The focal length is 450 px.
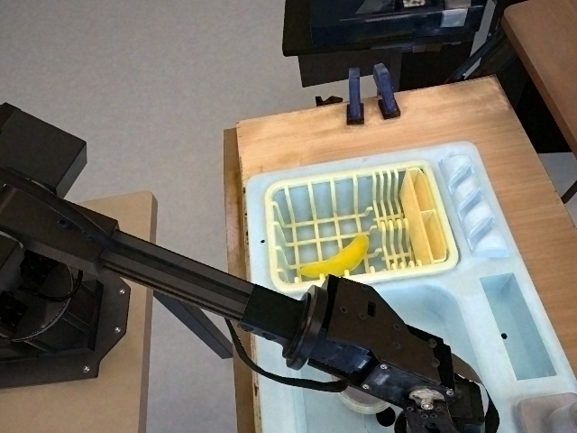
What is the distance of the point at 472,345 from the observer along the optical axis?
0.389m

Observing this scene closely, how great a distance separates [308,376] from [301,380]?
0.165 metres

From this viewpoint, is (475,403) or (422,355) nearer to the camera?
(422,355)

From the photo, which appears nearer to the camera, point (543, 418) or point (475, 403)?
point (475, 403)

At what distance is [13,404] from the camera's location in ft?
1.720

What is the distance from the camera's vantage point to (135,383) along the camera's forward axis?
20.34 inches

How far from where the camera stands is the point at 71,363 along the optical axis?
53.4 centimetres

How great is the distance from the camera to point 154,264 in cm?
25.5

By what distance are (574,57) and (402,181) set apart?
25.0cm

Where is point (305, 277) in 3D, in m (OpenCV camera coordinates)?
(0.018, 0.067, 0.500)

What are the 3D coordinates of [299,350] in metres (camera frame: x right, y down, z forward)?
(0.006, 0.071, 0.239)

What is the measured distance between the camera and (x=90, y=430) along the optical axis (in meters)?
0.497

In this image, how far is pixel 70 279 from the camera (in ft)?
1.611

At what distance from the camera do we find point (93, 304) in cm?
54.9

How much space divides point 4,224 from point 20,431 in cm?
39.1

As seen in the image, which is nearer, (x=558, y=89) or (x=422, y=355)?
(x=422, y=355)

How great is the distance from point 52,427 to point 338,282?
1.380 ft
